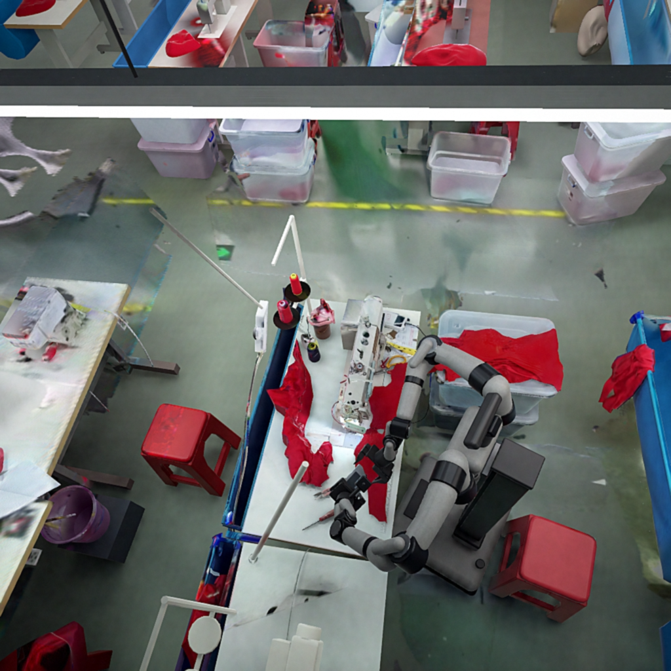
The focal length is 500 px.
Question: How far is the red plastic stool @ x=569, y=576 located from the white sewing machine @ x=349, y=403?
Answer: 1.14 m

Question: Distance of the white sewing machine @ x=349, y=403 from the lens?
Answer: 1.85 m

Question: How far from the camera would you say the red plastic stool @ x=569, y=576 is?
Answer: 1.98 m

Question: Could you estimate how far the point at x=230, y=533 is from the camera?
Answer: 1.86 m

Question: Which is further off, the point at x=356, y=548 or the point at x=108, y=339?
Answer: The point at x=108, y=339

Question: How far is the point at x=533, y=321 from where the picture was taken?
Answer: 2.35 m

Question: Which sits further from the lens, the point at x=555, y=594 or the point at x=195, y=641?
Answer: The point at x=555, y=594

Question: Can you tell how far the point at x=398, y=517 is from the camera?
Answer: 2.40 m

